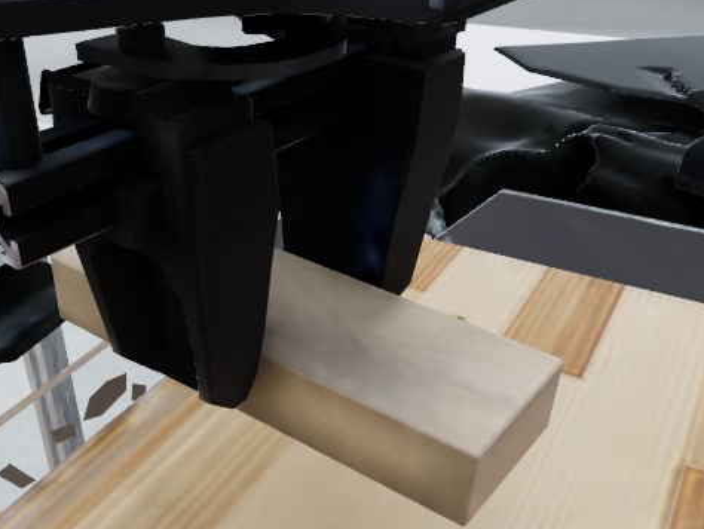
Between the point at column 278, row 159 and the wooden rectangular block @ column 455, row 381, the distance is 2 inches.
The depth of the wooden rectangular block @ column 455, row 381 is 5 inches.
The point at column 547, row 397 is at a depth of 5 inches.
